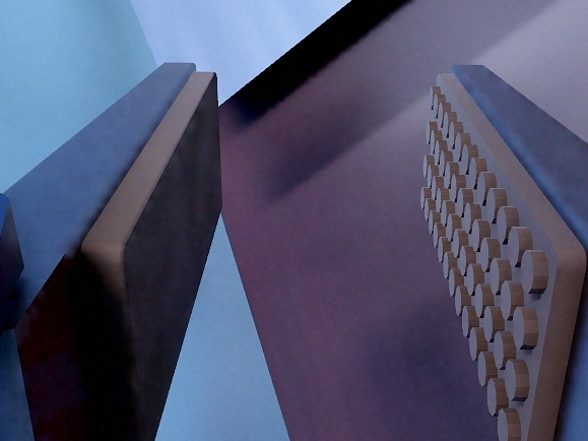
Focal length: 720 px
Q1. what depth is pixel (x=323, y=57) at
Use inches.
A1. Around 7.6 in.

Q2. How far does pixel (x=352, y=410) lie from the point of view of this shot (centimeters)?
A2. The camera is 18.5 cm from pixel (x=352, y=410).

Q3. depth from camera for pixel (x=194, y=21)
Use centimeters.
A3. Maybe 16.8 cm.

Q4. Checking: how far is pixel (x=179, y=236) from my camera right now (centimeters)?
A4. 7.1 cm, roughly.

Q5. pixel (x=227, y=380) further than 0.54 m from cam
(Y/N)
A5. N.

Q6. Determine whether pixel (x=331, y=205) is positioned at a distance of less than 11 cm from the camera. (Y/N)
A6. N.

